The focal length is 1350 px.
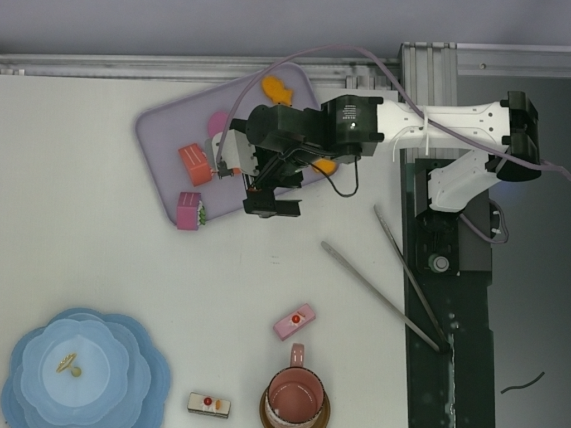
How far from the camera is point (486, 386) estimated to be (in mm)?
2176

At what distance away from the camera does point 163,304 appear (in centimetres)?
219.6

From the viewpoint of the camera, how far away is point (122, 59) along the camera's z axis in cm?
236.3

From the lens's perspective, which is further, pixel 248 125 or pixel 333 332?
pixel 333 332

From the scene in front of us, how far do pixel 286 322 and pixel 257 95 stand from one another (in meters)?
0.407

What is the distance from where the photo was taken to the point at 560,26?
229.5 cm

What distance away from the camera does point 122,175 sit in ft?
7.405

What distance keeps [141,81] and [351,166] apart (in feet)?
1.269

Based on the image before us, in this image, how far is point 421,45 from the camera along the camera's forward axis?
7.709 ft

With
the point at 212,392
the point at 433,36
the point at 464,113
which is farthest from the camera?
the point at 433,36

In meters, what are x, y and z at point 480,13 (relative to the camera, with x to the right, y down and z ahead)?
(0.325, -0.333, 2.244)

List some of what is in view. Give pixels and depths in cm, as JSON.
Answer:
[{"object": "pink mug", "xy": [289, 403], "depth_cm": 214.3}, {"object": "coral red cake", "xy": [196, 166], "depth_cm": 221.4}, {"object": "orange fish", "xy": [272, 88], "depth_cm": 229.5}, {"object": "pink striped cake", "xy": [300, 315], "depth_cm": 216.0}, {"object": "purple cake wedge", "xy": [192, 218], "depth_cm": 219.0}]

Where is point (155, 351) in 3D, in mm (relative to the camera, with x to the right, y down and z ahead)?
(-208, 219, 2154)

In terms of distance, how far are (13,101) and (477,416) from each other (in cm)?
93.3

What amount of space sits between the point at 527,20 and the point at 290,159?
608 mm

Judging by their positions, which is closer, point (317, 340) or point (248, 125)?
point (248, 125)

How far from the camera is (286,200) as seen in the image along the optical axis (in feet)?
6.428

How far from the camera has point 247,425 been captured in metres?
2.145
